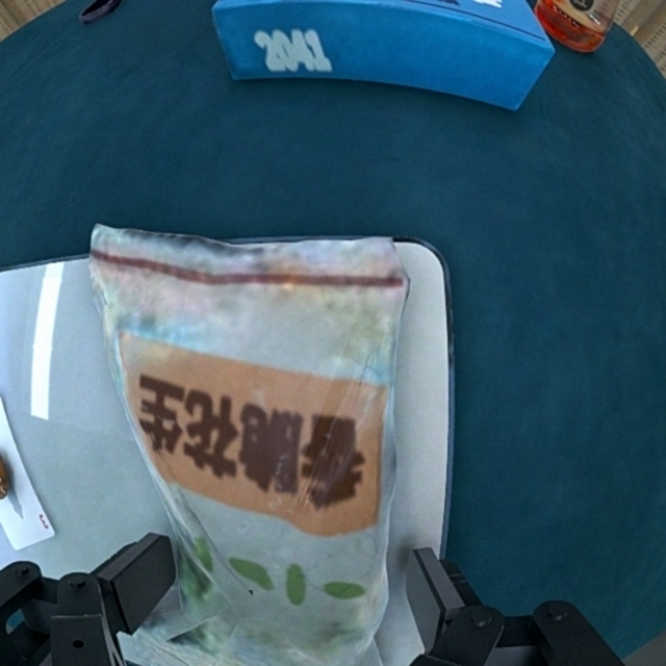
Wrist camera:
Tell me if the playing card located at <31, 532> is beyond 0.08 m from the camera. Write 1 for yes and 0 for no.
1
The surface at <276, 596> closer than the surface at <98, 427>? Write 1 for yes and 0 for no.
1
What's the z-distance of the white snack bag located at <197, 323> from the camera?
Roughly 0.095 m.
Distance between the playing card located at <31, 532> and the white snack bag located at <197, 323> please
~0.167 m
